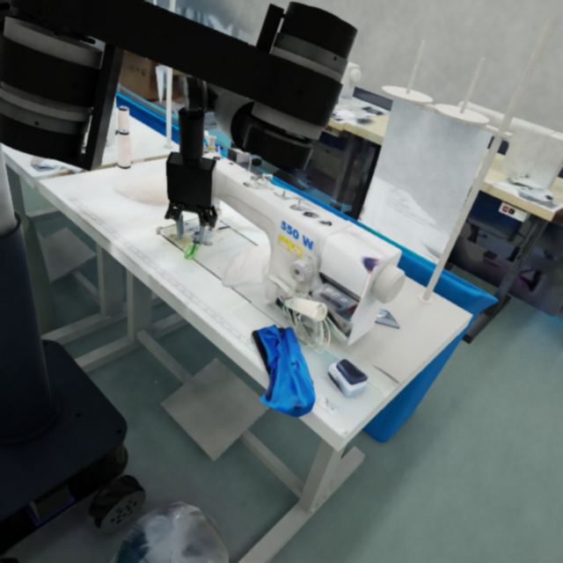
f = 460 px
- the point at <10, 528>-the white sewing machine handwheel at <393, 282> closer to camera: the white sewing machine handwheel at <393, 282>
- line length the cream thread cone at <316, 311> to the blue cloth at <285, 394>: 16.5 centimetres
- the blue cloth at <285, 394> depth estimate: 79.3 centimetres
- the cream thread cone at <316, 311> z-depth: 86.1 centimetres
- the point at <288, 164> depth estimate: 48.3 centimetres
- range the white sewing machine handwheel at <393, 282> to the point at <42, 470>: 93.3 centimetres
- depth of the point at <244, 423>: 151.1 centimetres
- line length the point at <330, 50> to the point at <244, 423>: 128.6 centimetres
